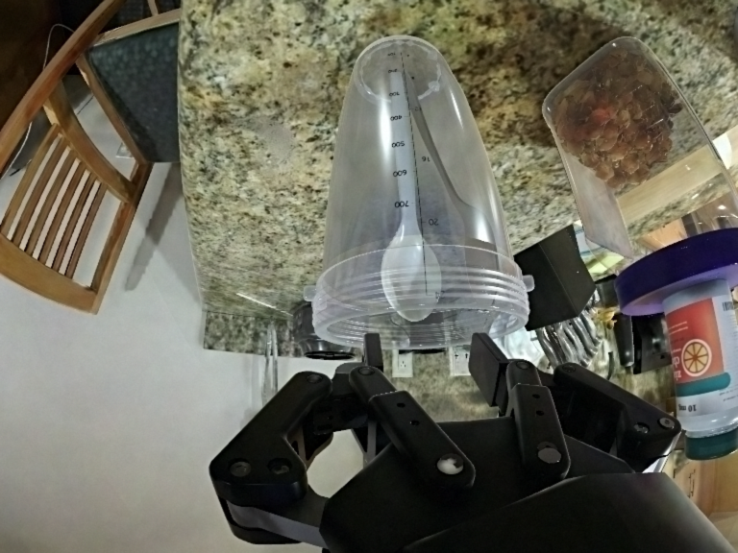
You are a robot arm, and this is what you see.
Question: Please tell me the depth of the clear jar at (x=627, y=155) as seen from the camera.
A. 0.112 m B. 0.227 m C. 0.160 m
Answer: C

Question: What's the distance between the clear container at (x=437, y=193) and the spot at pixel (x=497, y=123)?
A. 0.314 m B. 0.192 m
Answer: B

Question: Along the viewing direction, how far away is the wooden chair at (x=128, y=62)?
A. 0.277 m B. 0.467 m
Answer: B

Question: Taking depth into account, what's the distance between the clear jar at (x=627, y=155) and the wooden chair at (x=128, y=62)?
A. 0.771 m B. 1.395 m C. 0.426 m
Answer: A

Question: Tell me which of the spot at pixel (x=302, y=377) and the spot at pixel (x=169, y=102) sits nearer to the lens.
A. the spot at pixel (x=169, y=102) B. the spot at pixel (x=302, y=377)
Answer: B

